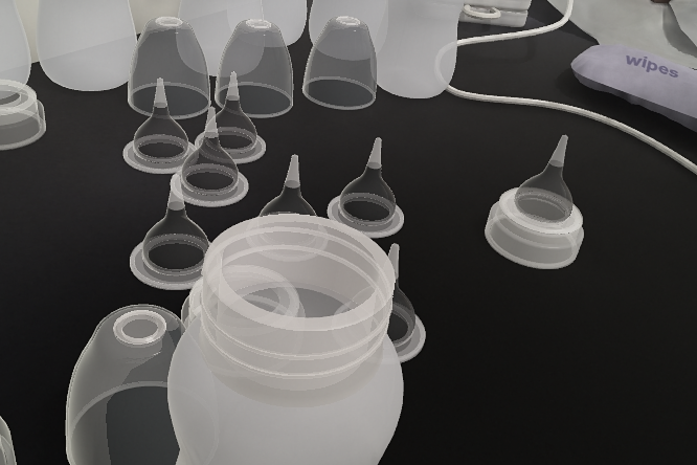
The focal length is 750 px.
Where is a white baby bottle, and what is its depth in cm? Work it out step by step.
Position in the image: (286, 411)
Endpoints: (171, 358), (398, 358)
Apparent size = 398 − 171 = 227 px
True size ≈ 4.6 cm
Depth = focal length × true size ÷ apparent size = 750 × 4.6 ÷ 227 = 15.2 cm
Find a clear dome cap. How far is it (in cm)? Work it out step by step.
Position in the image: (340, 67)
Endpoints: (339, 15), (339, 109)
Apparent size = 109 − 15 = 94 px
True size ≈ 5.4 cm
Depth = focal length × true size ÷ apparent size = 750 × 5.4 ÷ 94 = 43.1 cm
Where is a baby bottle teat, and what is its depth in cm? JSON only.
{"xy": [169, 138], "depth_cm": 35.5}
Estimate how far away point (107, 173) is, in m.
0.350
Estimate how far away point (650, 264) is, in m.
0.349
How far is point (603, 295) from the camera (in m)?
0.324
